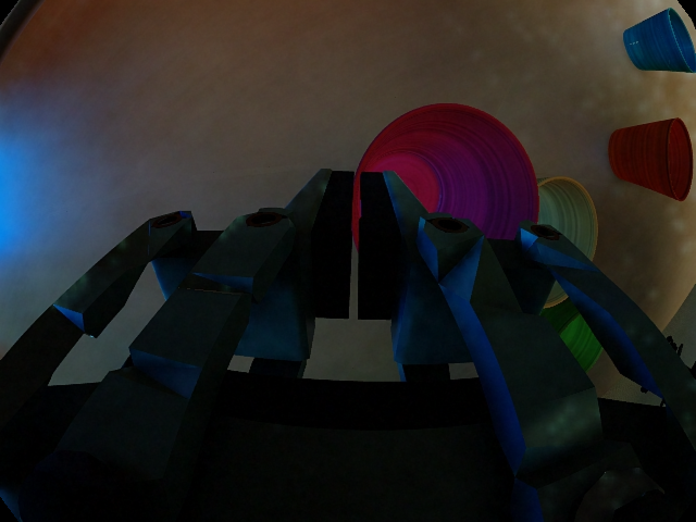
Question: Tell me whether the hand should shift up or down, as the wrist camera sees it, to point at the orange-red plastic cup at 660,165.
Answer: up

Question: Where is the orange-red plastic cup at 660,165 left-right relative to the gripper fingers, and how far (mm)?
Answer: 260 right

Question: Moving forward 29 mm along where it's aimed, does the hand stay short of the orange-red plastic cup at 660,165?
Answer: Yep.

